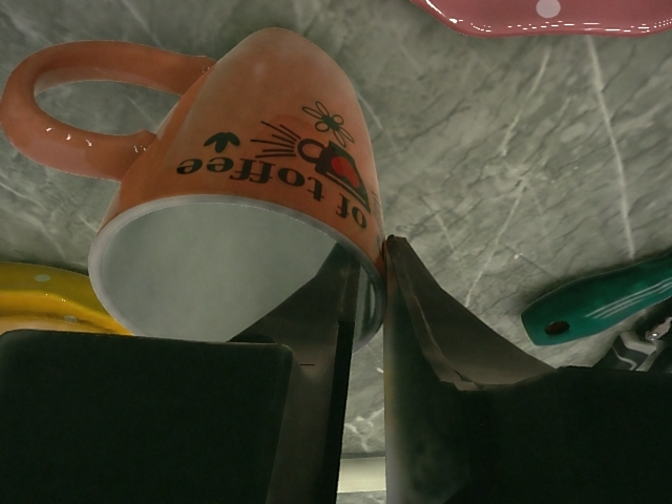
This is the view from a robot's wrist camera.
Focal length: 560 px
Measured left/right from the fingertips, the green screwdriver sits 5 inches to the right.
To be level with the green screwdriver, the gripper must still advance 2 inches.
